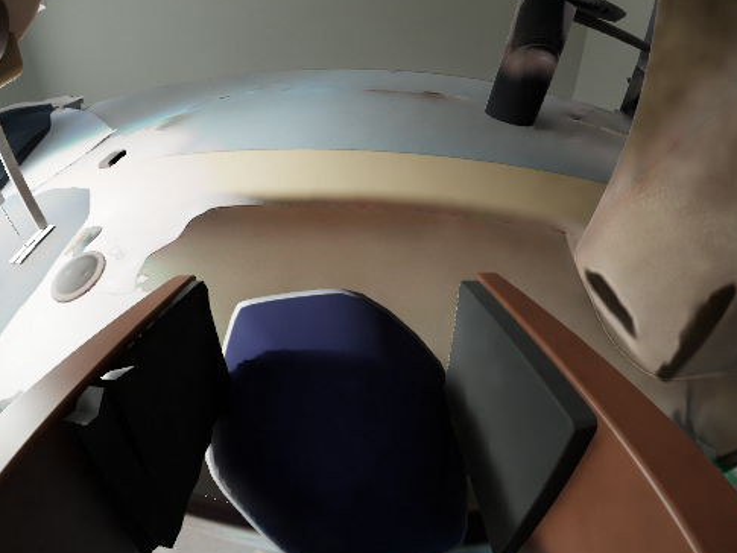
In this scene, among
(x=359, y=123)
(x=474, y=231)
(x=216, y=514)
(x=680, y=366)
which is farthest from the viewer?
(x=359, y=123)

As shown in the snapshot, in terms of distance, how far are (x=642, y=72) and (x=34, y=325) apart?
592 millimetres

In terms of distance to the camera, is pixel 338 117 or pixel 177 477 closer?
pixel 177 477

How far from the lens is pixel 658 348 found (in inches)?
3.45

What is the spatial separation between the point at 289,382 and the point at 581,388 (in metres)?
0.04

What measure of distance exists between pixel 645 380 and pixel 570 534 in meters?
0.10

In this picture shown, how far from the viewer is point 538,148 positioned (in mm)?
217

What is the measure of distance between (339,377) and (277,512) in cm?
2.3

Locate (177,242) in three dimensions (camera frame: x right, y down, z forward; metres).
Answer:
(-0.081, -0.015, 0.131)

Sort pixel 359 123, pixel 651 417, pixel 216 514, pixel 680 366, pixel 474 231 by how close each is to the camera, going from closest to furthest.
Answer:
pixel 651 417
pixel 216 514
pixel 680 366
pixel 474 231
pixel 359 123

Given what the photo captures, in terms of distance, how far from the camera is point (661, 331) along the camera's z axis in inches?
3.34

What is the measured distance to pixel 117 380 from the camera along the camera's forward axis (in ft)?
0.09

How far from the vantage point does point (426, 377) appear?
0.204ft

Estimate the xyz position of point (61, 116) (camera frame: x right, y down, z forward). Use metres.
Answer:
(-0.375, -0.206, 0.276)

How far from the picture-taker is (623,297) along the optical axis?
9.9 cm

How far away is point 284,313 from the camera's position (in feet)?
0.25

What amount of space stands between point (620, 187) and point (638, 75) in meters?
0.39

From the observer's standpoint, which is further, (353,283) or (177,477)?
(353,283)

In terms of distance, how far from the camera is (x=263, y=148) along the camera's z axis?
195 millimetres

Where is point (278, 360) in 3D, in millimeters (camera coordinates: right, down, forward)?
(-15, 15, 57)

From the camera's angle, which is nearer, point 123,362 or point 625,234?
point 123,362

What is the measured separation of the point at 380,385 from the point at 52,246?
17.2 centimetres

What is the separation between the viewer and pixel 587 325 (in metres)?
0.11
